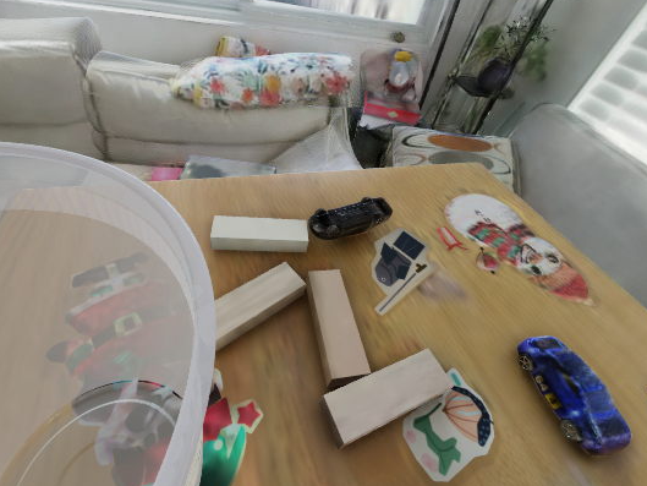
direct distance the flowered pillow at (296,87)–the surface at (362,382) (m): 1.204
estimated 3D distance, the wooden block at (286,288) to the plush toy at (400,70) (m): 1.381
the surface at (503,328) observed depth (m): 0.239
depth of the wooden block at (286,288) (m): 0.209
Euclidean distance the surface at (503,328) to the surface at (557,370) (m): 0.043
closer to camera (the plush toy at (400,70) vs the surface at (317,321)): surface at (317,321)
